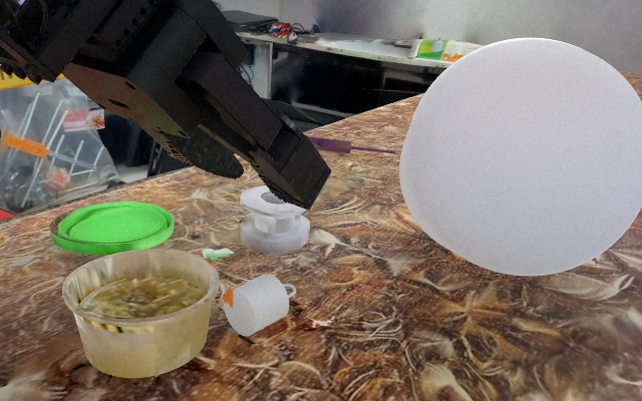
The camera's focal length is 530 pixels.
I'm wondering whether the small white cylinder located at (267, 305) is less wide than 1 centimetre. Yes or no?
no
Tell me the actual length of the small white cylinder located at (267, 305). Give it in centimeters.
~4.2 centimetres
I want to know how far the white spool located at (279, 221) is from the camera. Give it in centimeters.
~37.2 centimetres
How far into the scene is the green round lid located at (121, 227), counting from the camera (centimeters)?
~38.1 centimetres
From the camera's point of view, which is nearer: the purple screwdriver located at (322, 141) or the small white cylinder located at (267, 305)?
the small white cylinder
